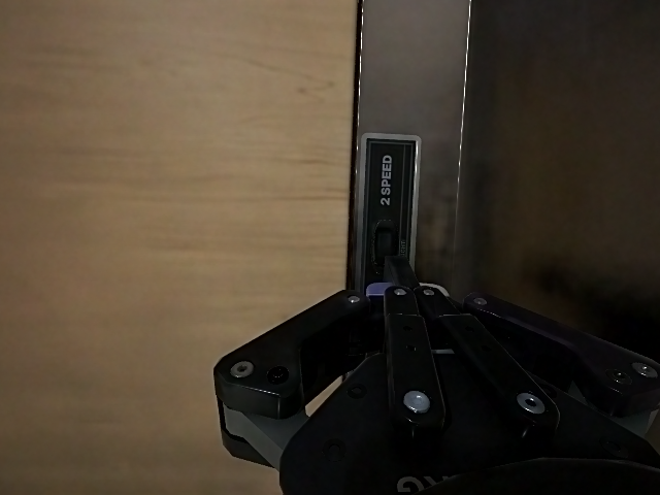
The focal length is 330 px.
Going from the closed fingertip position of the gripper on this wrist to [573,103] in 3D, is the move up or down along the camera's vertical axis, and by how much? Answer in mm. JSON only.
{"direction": "up", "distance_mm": 74}

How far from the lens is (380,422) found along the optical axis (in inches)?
2.91

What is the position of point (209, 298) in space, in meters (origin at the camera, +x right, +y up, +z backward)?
(-0.071, -0.031, -0.204)

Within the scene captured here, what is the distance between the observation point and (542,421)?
6.6 centimetres

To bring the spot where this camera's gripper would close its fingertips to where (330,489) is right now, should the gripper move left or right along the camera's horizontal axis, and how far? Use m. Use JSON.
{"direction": "left", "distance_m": 0.034}

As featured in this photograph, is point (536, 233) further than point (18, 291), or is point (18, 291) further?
point (18, 291)

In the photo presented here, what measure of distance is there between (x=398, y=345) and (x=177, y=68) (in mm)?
199

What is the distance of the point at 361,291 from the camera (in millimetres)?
201

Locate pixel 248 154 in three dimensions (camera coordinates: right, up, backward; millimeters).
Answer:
(-47, 55, -198)

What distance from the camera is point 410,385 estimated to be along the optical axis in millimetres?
75

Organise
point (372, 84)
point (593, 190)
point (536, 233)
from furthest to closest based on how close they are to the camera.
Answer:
point (372, 84) > point (536, 233) > point (593, 190)

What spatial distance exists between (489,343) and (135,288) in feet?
0.65

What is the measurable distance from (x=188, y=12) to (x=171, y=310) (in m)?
0.17

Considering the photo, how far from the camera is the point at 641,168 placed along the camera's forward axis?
109mm

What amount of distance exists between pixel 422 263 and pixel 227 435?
0.14 metres

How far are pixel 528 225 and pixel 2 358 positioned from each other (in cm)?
30.6

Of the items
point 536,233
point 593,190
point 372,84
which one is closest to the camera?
point 593,190

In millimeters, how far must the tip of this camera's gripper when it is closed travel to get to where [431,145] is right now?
83

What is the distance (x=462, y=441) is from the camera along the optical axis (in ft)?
0.23

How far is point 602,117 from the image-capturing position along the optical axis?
121mm

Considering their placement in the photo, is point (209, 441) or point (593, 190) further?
point (209, 441)

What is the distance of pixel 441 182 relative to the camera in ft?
0.64

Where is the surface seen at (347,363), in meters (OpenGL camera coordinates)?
(0.007, -0.043, -0.120)

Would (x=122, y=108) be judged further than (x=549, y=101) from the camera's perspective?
Yes

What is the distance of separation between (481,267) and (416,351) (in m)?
0.11

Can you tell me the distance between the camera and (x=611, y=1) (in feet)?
0.39

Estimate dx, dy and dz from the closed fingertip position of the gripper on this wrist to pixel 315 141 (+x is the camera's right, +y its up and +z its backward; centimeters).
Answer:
(-4.2, 7.6, -2.5)
